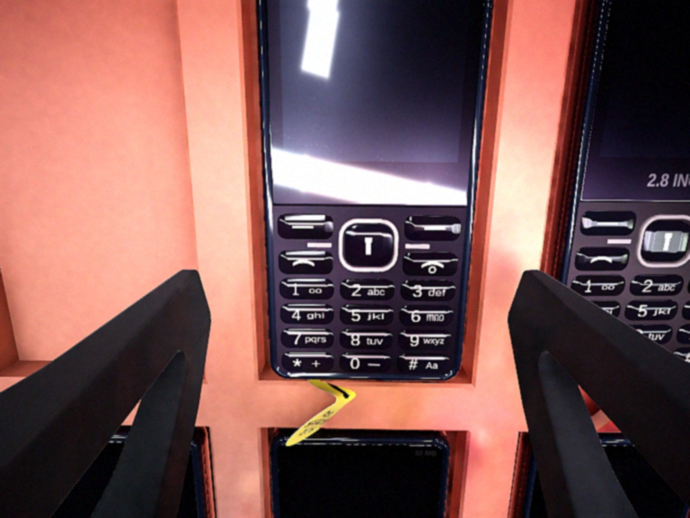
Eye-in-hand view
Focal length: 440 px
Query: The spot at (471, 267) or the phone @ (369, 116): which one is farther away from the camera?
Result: spot at (471, 267)
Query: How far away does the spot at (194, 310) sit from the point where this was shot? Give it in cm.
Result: 8.1
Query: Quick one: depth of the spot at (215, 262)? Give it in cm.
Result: 11.8
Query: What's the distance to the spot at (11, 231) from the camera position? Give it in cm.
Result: 12.7
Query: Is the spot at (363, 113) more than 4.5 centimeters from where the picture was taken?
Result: yes
